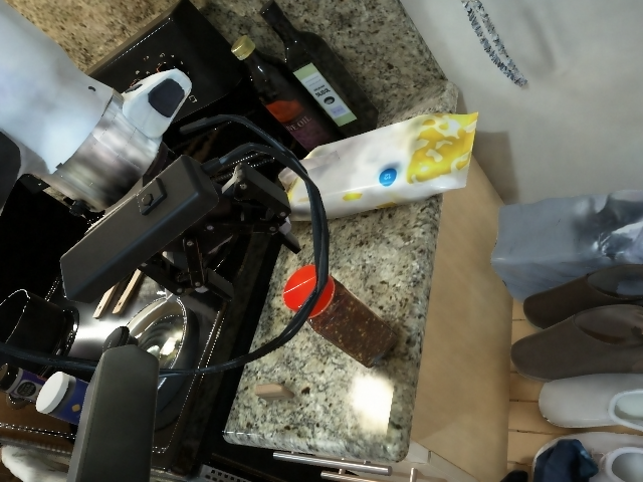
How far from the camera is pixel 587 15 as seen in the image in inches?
28.26

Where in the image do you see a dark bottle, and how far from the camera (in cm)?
(346, 100), 83.8 cm

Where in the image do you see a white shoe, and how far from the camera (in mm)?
(615, 391), 752 mm

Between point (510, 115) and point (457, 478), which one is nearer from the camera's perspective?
point (457, 478)

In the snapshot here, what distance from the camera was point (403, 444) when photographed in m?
0.553

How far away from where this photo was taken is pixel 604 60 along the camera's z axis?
76.9 cm

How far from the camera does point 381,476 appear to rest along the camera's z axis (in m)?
0.873

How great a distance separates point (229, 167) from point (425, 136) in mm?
456

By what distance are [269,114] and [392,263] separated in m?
0.394

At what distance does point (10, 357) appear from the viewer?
3.217ft

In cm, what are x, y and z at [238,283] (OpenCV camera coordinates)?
(-12.9, 6.7, 78.7)

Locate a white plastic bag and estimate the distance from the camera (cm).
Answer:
(440, 157), 69.2 cm

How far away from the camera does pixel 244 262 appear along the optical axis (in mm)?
807

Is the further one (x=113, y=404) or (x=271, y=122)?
(x=271, y=122)

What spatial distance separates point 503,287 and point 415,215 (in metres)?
0.399

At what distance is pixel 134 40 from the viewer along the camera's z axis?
2.775 ft

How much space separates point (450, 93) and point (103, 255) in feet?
2.147

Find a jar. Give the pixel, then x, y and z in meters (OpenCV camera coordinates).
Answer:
(342, 325), at (0.023, 0.094, 0.561)

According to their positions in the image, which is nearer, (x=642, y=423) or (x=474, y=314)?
(x=642, y=423)

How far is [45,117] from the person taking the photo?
33.6 cm

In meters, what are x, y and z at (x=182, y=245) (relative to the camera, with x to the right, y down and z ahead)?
(-0.128, 0.004, 0.463)
